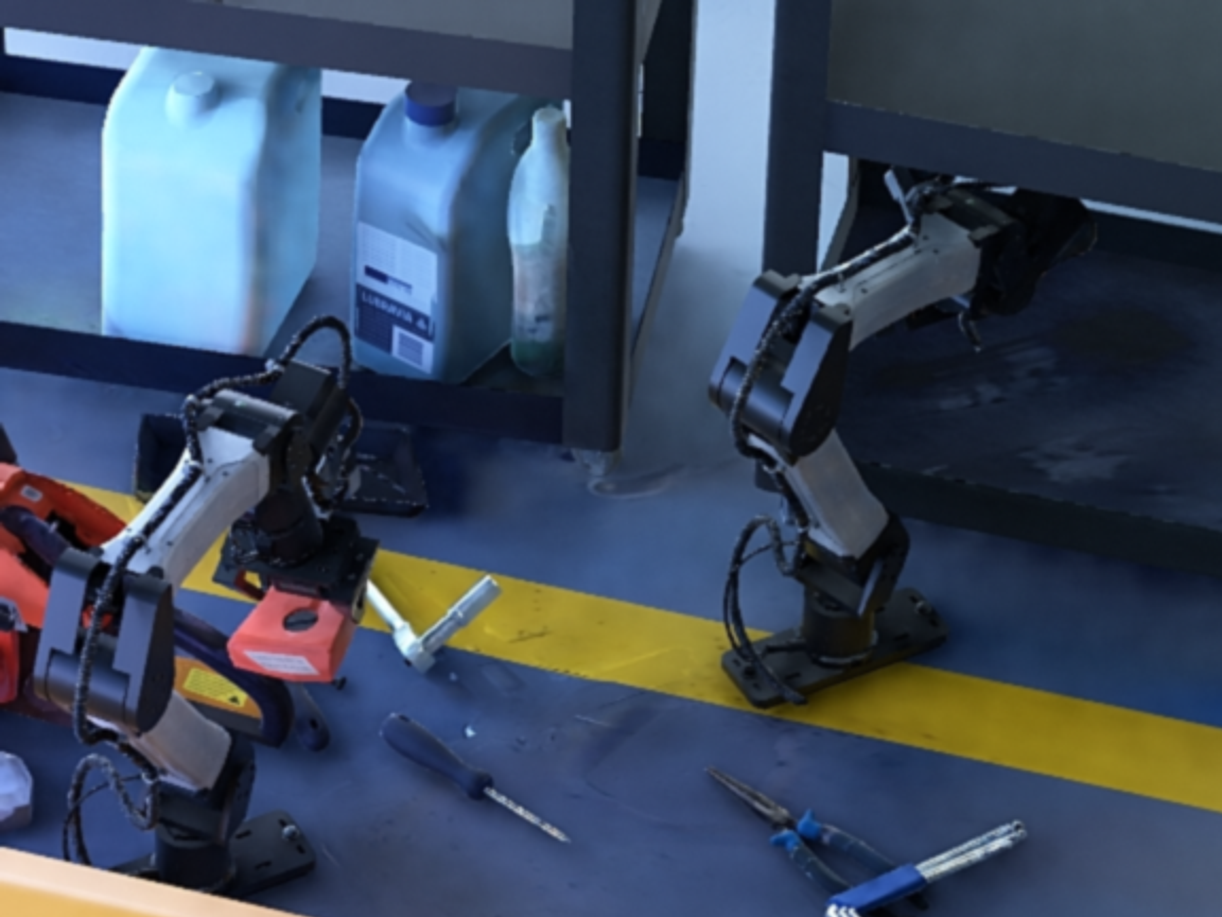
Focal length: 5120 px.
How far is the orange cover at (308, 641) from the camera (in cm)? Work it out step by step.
Real span ~ 8.7 cm
Opposite edges: (244, 624), (345, 651)
Apparent span = sqrt((345 - 244)**2 + (651 - 624)**2) = 105 px
Distance from the camera = focal length * real span / apparent span = 5120 * 8.7 / 105 = 424.2 cm
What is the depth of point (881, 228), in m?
4.86
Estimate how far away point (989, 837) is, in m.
4.31
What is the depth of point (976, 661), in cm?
450.0
